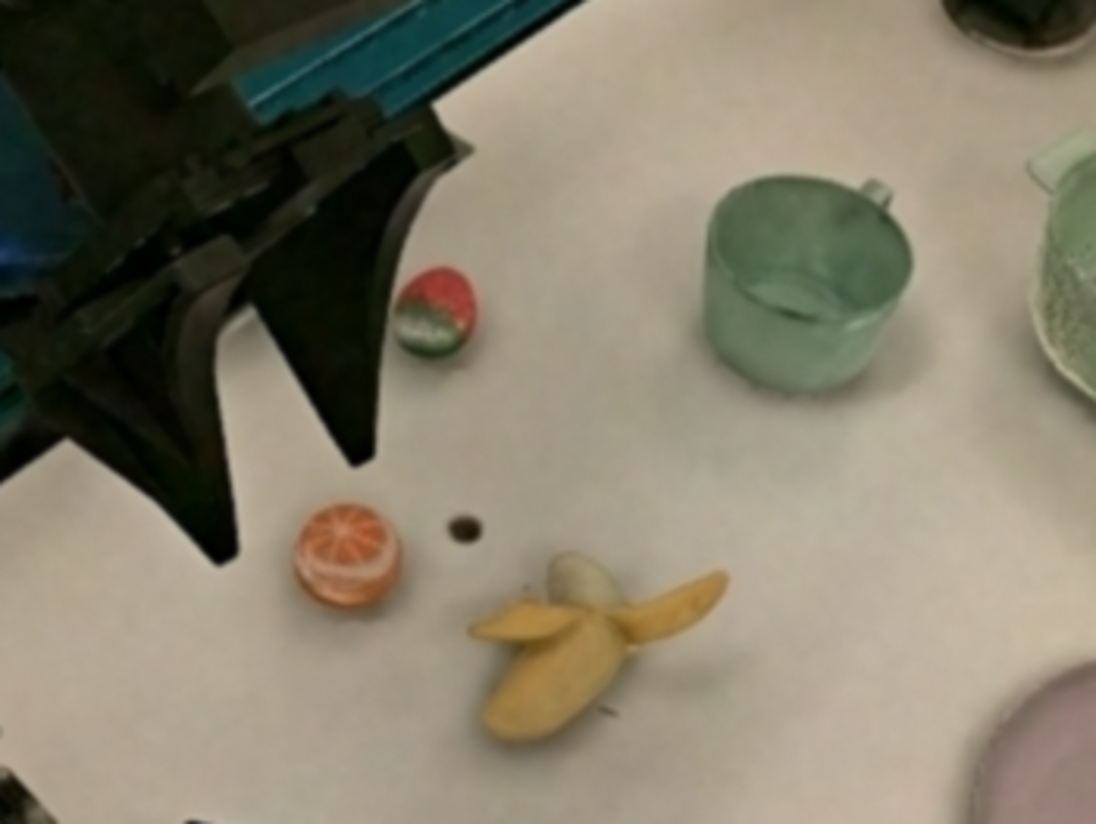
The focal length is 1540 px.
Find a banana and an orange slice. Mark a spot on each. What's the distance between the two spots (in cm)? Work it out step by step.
Banana: pixel (599, 621), depth ≈ 77.7 cm
Orange slice: pixel (349, 571), depth ≈ 79.6 cm
Difference across the image ≈ 13.1 cm
Depth difference = 79.6 − 77.7 = 1.9 cm
Distance = √(difference across the image² + depth difference²) = √(13.1² + 1.9²) = 13.2 cm
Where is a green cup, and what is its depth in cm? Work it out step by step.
Pixel: (765, 308)
Opposite edges: (807, 175), (807, 393)
Apparent size = 393 − 175 = 218 px
True size ≈ 13.7 cm
Depth = focal length × true size / apparent size = 1540 × 13.7 / 218 = 96.8 cm
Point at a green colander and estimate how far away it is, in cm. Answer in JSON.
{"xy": [1081, 170], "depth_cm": 96.5}
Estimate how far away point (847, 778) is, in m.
0.795
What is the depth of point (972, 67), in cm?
117.1
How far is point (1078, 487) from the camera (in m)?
0.929
